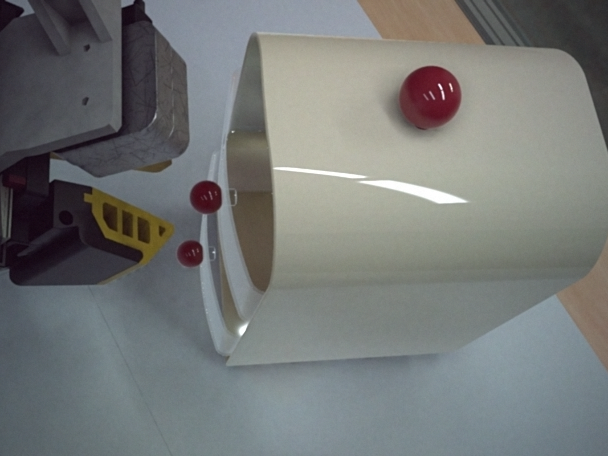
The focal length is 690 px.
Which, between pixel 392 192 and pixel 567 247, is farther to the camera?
pixel 567 247

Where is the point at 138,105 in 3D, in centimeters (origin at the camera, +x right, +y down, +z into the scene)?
(-5.3, -3.9, 21.9)

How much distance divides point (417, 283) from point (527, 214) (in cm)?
5.5

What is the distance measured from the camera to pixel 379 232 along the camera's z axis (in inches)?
11.09

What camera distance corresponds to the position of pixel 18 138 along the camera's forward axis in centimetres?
22.1

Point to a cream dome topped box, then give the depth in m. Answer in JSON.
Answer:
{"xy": [359, 253], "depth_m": 0.284}

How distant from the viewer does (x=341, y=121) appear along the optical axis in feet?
0.929

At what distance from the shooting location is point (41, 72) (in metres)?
0.227

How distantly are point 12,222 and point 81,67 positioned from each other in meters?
0.078

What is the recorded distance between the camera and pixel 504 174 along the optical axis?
292mm

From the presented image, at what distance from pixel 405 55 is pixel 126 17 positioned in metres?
0.126

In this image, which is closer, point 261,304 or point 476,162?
point 476,162

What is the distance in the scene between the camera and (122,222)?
0.986 feet

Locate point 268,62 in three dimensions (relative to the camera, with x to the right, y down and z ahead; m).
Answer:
(-0.015, -0.068, 0.286)

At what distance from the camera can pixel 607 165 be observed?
0.306m

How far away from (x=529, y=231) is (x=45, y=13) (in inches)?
8.18

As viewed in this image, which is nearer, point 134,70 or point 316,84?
point 134,70

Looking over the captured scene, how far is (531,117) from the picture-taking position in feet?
1.005
